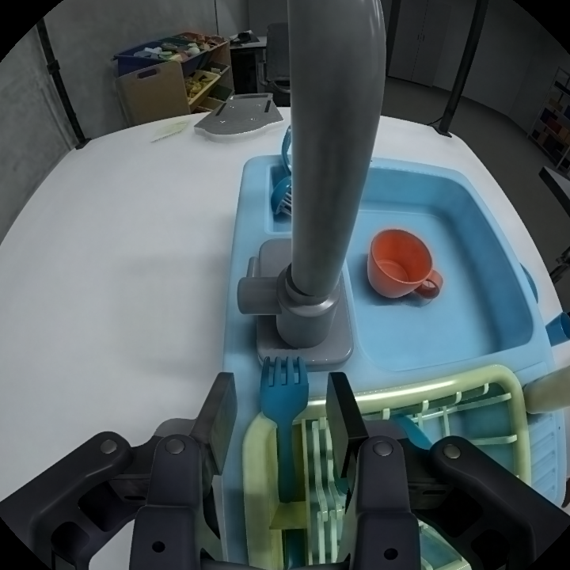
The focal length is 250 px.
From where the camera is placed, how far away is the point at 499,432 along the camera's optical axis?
11.3 centimetres

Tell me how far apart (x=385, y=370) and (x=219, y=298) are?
189 mm

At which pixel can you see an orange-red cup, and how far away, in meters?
(412, 260), 0.224 meters

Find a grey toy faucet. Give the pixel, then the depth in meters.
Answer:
[343,114], 0.034 meters

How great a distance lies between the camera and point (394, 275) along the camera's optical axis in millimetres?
235

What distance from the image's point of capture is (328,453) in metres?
0.136

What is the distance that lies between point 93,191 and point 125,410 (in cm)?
43.3

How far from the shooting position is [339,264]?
2.92 inches

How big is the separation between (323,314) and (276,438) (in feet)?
0.348

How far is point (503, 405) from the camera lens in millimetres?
116

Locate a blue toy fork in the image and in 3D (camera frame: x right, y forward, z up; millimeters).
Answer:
(289, 406), at (2, 112, -58)

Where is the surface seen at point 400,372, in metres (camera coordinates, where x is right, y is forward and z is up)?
(0.067, 0.130, -0.050)

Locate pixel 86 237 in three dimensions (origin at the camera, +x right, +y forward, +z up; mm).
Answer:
(-326, 322, 79)

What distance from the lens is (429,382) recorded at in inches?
4.63

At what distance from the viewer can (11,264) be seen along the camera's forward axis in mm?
306

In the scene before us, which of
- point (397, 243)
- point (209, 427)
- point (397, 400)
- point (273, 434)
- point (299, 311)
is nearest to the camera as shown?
point (209, 427)

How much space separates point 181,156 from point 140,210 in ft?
0.510

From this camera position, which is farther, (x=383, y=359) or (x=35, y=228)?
(x=35, y=228)

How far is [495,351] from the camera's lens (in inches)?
7.15

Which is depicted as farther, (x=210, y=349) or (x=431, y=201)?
(x=431, y=201)

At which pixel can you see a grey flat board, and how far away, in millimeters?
[250, 119], 451 millimeters
